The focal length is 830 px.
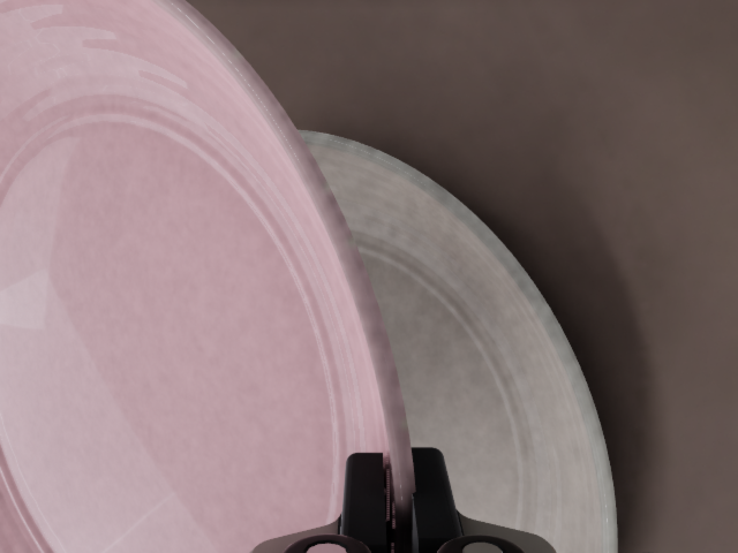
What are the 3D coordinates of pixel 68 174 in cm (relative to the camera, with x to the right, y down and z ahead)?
(-7.3, -2.5, 20.1)

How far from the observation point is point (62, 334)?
0.210 metres

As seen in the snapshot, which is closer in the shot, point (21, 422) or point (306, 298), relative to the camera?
point (306, 298)

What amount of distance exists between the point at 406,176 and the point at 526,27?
52mm

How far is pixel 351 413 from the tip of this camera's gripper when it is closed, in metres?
0.020

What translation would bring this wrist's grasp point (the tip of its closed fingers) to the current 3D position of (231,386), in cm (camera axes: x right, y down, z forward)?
(-3.4, -1.6, 3.1)

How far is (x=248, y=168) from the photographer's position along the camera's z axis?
16.5 cm

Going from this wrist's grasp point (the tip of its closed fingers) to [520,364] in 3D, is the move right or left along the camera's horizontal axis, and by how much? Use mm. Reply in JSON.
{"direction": "right", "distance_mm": 36}

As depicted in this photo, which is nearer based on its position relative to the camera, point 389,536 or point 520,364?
point 389,536

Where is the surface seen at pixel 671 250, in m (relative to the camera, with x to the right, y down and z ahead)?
(0.074, -0.006, 0.202)

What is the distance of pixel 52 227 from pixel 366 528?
13.1 cm

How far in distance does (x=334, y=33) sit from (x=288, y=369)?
0.405 ft

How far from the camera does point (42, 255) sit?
21.2 cm

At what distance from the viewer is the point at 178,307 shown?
0.183m

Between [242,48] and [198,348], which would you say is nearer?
[198,348]

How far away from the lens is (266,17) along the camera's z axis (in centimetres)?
26.3

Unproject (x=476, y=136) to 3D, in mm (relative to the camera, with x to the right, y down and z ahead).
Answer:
(30, -39, 227)

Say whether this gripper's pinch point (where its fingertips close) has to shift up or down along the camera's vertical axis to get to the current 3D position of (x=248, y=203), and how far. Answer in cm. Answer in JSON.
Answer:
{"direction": "up", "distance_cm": 5.5}

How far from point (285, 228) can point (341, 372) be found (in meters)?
0.030

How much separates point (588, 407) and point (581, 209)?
0.054 m

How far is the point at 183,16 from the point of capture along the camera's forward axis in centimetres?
13.5

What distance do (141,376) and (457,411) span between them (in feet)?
0.297

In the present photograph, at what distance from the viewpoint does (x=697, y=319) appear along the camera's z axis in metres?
0.200

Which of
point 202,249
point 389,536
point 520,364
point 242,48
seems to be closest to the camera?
point 389,536

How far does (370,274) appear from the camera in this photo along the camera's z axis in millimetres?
248

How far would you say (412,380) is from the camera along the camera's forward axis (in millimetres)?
243

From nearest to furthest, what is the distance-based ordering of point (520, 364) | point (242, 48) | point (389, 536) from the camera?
point (389, 536), point (520, 364), point (242, 48)
